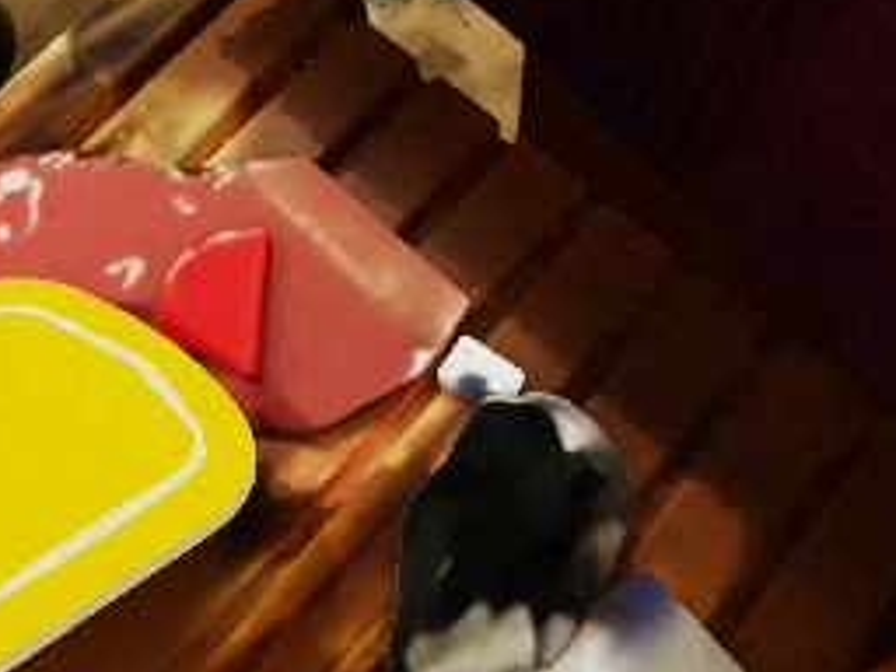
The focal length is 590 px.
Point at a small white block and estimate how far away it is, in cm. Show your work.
Position in the image: (505, 379)
Edges: (448, 356), (506, 395)
Size in the image = sqrt((506 - 448)**2 + (395 - 356)**2) = 70 px
Real size ~ 3.4 cm
Depth = focal length * real size / size in the image = 590 * 3.4 / 70 = 28.7 cm
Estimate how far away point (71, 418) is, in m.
0.216
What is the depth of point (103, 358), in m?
0.234
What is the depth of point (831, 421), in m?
0.302
